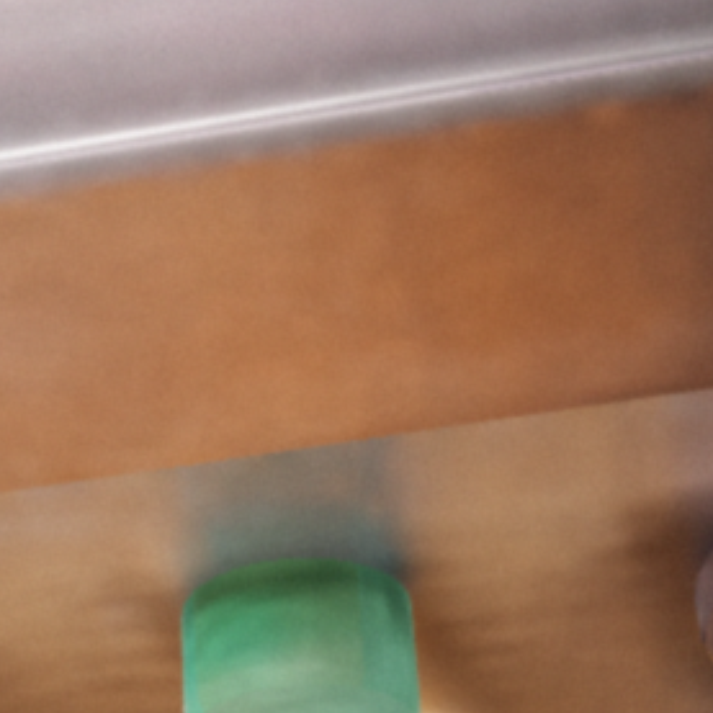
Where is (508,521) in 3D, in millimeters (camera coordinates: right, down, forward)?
(14, 15, 194)

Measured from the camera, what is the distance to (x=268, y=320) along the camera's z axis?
0.146 m

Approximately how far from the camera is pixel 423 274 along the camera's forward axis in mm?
143

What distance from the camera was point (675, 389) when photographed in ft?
0.513

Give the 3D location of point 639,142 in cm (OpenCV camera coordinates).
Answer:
(1.7, -1.3, 13.3)

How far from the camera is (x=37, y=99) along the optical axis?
5.28 inches

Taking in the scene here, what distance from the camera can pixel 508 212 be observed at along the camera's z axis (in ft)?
0.452

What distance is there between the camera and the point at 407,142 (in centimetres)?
13.2

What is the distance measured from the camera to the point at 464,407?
6.17 inches

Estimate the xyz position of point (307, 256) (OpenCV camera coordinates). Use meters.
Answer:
(-0.003, -0.006, 0.140)

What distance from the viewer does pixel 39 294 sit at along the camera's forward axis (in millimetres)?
142

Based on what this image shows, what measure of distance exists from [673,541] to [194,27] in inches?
3.31

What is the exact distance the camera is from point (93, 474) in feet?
0.529
